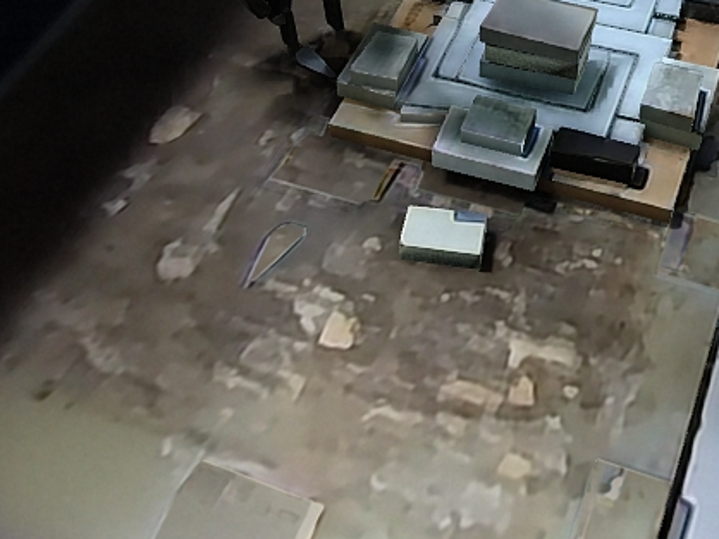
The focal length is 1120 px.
How much jaw opening does the small white block @ <432, 235> require? Answer in centimeters. No need to be exact. Number only.

4

How far from the camera would you say the small white block @ <432, 235> is? Answer in centimeters. No need to be exact. Number only.

84

Checking: how far is the grey block @ <539, 62> from the small white block @ <432, 235>? Answer in centimeters. No need to be exact. Number only.

18

Before I go further, how long is the small white block @ <432, 235>? Answer in centimeters. No need to be exact. Number only.

6

Tell me how far into the scene the grey block @ <539, 62> sits, measured from the camera. Answer in centimeters. No need to be exact. Number only.

91

